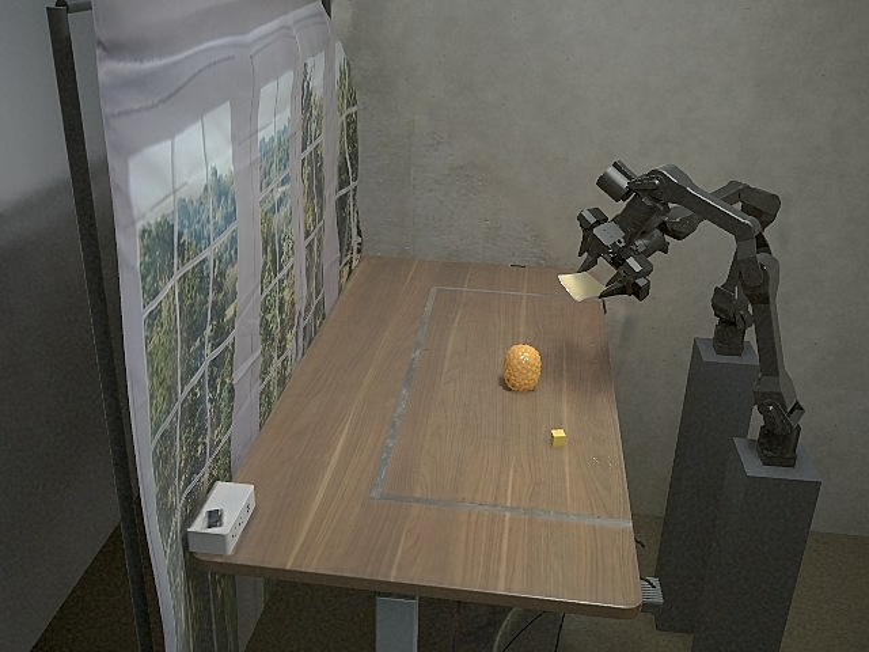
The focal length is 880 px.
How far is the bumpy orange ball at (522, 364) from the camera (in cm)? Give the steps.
Physical span: about 10.3 cm
Endpoints: (522, 345), (522, 390)
Apparent span = 390 - 345 = 45 px
Distance from the camera = focal length * physical span / apparent span = 880 * 10.3 / 45 = 201.4 cm
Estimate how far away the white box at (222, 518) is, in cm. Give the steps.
Physical span: about 8.1 cm
Endpoints: (200, 506), (242, 529)
Apparent span = sqrt((242 - 200)^2 + (529 - 506)^2) = 48 px
Distance from the camera = focal length * physical span / apparent span = 880 * 8.1 / 48 = 148.5 cm
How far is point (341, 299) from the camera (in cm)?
243.4
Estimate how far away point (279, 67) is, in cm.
163.9
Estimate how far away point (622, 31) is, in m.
2.411
